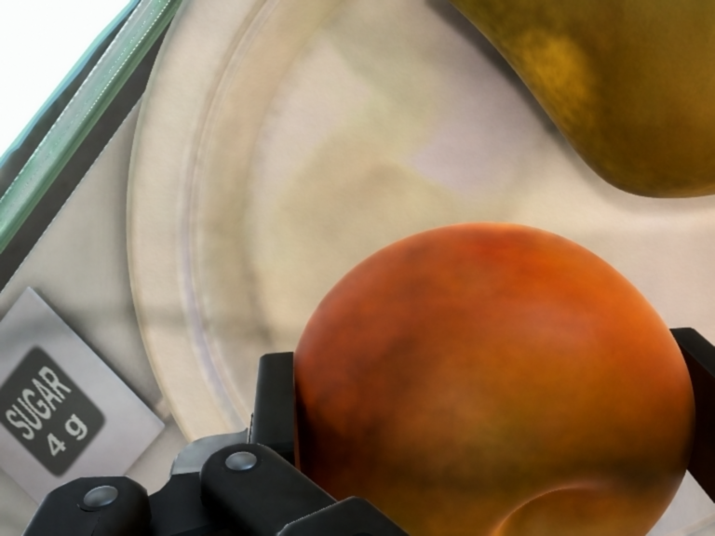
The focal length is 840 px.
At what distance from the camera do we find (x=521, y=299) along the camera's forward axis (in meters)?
0.131

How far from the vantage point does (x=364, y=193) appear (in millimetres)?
224

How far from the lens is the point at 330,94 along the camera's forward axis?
0.710 feet

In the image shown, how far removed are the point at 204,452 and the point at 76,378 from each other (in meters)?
0.112

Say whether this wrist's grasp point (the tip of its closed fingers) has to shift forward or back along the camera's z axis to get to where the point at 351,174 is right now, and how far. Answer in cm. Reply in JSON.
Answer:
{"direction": "forward", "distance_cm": 4.9}

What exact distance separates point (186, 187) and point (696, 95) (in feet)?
0.382

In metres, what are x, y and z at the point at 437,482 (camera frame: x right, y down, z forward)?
(0.012, 0.032, 0.127)

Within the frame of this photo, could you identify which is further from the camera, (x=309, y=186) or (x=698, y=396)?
(x=309, y=186)

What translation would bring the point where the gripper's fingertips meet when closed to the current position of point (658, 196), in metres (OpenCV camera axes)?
(0.044, -0.037, 0.014)

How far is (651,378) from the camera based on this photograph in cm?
13.3

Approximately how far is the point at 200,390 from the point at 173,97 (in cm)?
7.5

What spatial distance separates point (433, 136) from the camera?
221 millimetres

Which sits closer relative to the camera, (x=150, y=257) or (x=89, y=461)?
(x=150, y=257)

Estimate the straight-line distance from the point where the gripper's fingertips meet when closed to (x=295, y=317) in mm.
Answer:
72

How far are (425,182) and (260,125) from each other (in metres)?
0.046

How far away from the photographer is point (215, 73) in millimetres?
197

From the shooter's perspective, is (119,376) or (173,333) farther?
(119,376)

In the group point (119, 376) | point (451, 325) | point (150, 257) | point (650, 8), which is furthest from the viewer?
point (119, 376)

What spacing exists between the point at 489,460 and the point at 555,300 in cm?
2.7

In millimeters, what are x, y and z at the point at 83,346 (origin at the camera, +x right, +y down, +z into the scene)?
(-75, 21, 229)

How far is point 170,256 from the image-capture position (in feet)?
0.684

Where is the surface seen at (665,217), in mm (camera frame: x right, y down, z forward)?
(85, -14, 231)

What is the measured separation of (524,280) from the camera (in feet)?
0.439

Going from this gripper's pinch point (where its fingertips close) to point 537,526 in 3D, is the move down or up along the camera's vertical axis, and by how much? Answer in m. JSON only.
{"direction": "down", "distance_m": 0.025}

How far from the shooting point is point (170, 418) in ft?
0.791

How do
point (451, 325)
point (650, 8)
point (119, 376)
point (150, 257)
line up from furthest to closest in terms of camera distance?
point (119, 376), point (150, 257), point (650, 8), point (451, 325)

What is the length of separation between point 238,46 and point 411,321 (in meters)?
0.098
